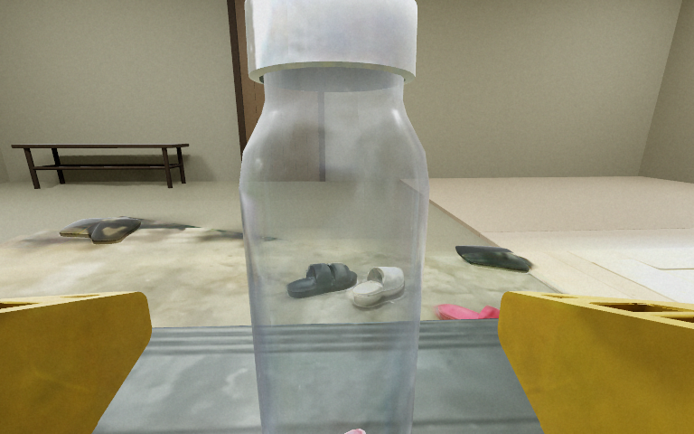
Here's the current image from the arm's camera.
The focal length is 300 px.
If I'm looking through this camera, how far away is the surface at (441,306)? 94.8 centimetres from the camera.
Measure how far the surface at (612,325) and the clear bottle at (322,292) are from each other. It's about 4.8 centimetres.
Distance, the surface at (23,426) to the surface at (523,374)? It comes to 9.9 centimetres.
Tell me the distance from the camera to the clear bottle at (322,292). It's 5.7 centimetres away.
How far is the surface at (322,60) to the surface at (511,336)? Close to 7.7 centimetres.
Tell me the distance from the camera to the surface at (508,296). Around 7.7 centimetres.
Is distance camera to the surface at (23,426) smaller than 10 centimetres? yes
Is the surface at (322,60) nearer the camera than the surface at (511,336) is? yes
